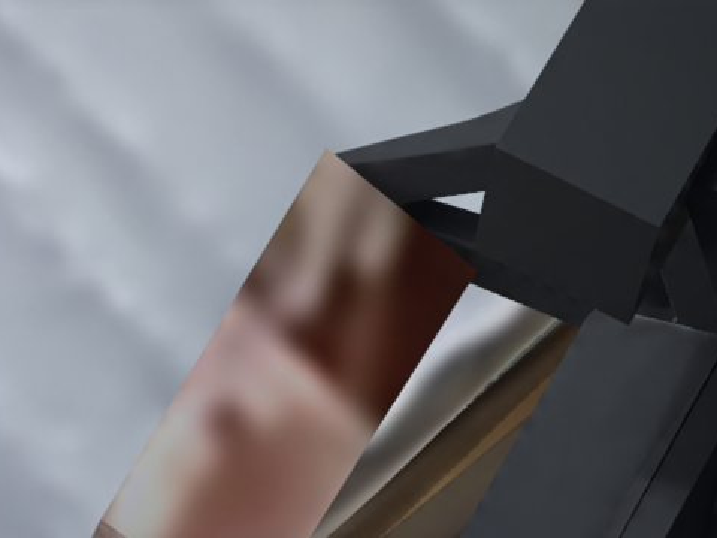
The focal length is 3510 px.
Question: Please report the distance between the lens and the surface at (105, 478). Tell me briefly.
Answer: Depth: 65.1 cm.

Question: Please report the distance between the lens and the surface at (350, 33). Tell me briefly.
Answer: Depth: 68.9 cm.

Question: Please report the distance between the lens and the surface at (157, 467). Tell me briefly.
Answer: Depth: 53.0 cm.

Question: Please report the distance between the lens and the surface at (453, 329). Tell me briefly.
Answer: Depth: 67.2 cm.

Question: Please report the distance between the lens and the surface at (590, 123). Tell me briefly.
Answer: Depth: 42.4 cm.

Question: Please report the distance between the lens and the surface at (571, 99). Tell me briefly.
Answer: Depth: 42.6 cm.

Question: depth from camera for the surface at (381, 446)
Tell me briefly.
Answer: Around 66.3 cm.

